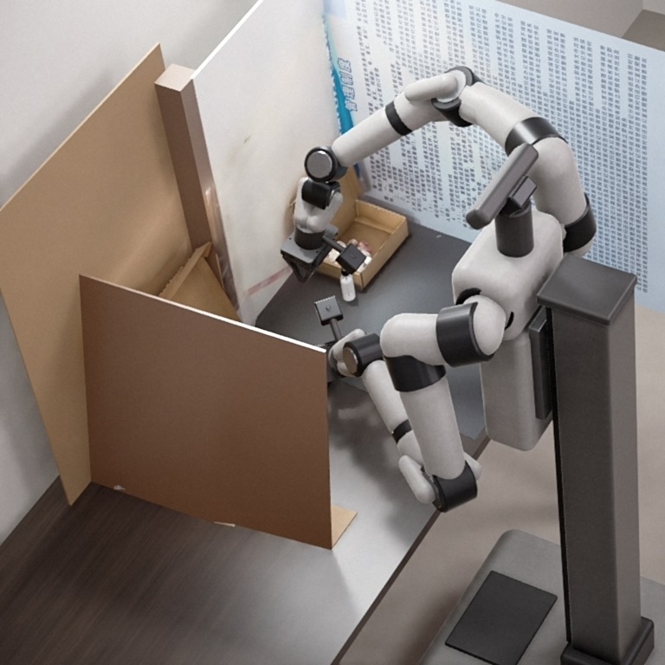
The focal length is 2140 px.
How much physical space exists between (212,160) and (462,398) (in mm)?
628

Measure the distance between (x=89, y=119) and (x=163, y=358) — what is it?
1.383ft

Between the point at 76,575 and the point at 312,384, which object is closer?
the point at 312,384

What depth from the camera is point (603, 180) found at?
3840mm

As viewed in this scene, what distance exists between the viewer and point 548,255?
3.421 m

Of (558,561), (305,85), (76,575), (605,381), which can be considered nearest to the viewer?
(605,381)

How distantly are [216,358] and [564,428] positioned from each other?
0.592 meters

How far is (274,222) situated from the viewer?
4.044 metres

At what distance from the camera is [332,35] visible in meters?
4.001

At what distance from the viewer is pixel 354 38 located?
3973mm

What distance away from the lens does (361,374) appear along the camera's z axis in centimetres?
362.1

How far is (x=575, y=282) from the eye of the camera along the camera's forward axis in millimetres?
3379

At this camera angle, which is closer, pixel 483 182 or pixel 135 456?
pixel 135 456

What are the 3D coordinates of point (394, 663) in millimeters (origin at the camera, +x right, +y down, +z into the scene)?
(128, 683, 4414)

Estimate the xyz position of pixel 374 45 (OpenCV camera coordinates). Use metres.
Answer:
(0.078, -0.530, 3.955)

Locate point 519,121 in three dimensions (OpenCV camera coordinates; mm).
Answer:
(301, -340, 3451)

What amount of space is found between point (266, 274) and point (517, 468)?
942mm

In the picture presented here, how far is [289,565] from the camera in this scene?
144.57 inches

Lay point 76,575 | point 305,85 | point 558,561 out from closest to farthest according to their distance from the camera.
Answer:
point 76,575 < point 305,85 < point 558,561

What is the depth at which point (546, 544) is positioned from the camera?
432.3 centimetres

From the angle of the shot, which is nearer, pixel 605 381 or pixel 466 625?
pixel 605 381

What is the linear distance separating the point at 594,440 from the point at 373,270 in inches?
29.04

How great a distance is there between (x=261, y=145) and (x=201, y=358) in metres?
0.525
